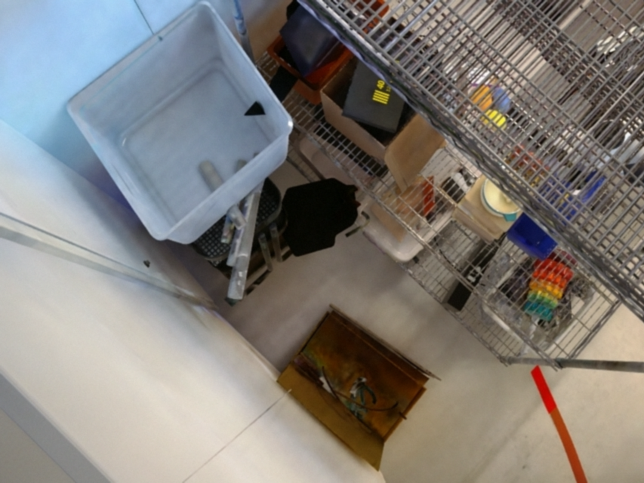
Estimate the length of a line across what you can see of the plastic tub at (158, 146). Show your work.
Actual size ≈ 46.6 cm
Edges: (132, 50), (239, 201)
Size in the image = √((239 − 132)² + (201 − 50)²) = 185 px
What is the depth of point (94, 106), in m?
1.724
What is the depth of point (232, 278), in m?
1.892
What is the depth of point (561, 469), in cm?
269.0
